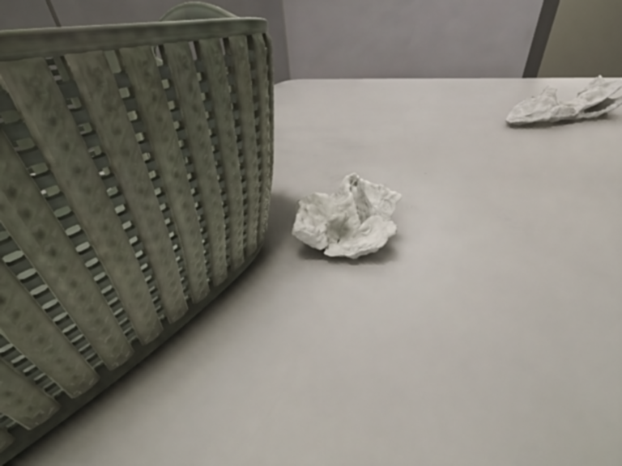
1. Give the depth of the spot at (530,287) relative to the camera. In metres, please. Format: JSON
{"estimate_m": 0.124}
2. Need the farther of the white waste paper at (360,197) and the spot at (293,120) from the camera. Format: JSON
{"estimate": "spot at (293,120)"}
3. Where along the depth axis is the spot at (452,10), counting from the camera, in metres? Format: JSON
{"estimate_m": 0.474}
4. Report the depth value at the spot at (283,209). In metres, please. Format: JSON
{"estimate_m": 0.190}
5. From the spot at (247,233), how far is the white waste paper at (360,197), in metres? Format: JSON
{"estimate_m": 0.061}
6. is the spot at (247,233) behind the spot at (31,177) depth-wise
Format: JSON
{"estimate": true}
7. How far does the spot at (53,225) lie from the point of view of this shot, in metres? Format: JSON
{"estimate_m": 0.068}
